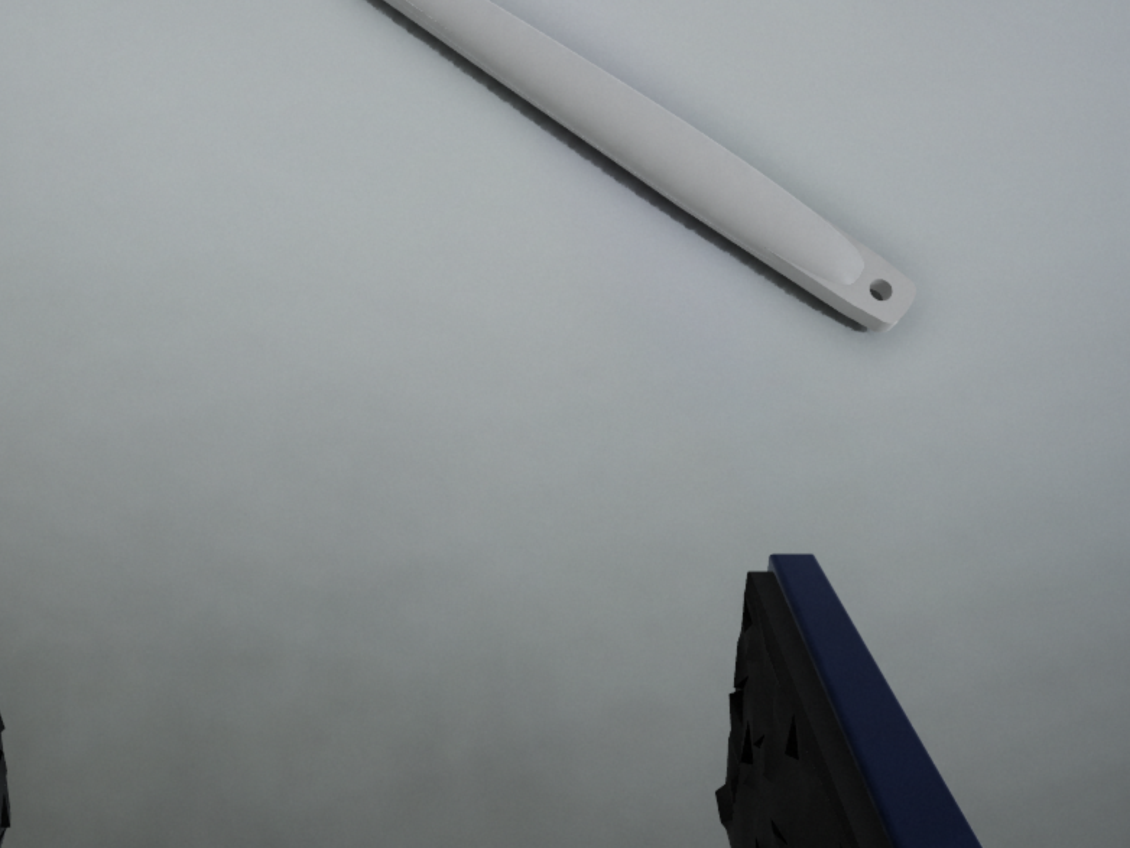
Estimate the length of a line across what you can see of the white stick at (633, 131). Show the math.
Physical size ≈ 1.2 cm
Opposite edges: (614, 161), (654, 101)
Size in pixels = sqrt((654 - 614)^2 + (161 - 101)^2) = 72 px
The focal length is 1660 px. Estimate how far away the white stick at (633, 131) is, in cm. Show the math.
Distance from the camera = focal length * physical size / size in pixels = 1660 * 1.2 / 72 = 27.7 cm
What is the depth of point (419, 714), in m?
0.247
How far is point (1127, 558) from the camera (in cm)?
26.7
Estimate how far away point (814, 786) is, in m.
0.113
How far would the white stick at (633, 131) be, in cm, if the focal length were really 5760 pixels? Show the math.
Distance from the camera = focal length * physical size / size in pixels = 5760 * 1.2 / 72 = 96.0 cm
